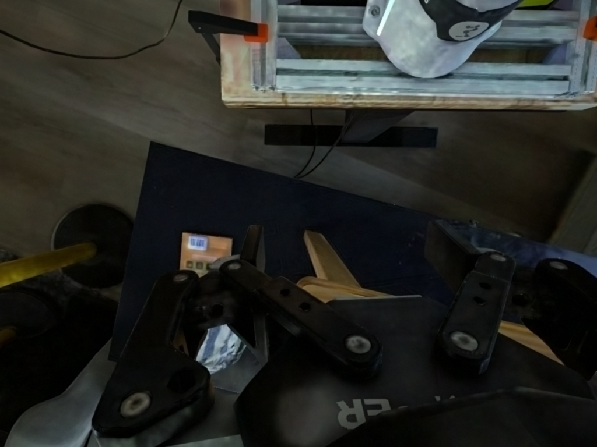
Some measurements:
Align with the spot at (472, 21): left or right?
Right.
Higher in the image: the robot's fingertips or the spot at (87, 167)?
The spot at (87, 167).
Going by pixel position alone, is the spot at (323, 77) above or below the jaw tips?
Above.
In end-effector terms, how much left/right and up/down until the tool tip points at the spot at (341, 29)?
Right: 0.049 metres, up: 0.152 metres.
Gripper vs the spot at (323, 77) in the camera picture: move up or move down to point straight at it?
Up.
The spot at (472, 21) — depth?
0.306 metres.
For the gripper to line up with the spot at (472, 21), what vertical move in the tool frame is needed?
Up: 0.136 metres.
